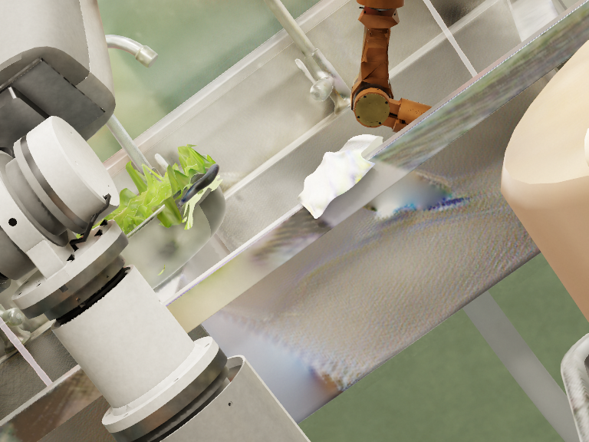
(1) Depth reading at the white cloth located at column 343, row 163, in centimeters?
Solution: The white cloth located at column 343, row 163 appears at a camera distance of 265 cm.
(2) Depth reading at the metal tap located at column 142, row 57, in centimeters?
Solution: The metal tap located at column 142, row 57 appears at a camera distance of 305 cm.
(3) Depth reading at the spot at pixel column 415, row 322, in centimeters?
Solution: The spot at pixel column 415, row 322 appears at a camera distance of 278 cm.
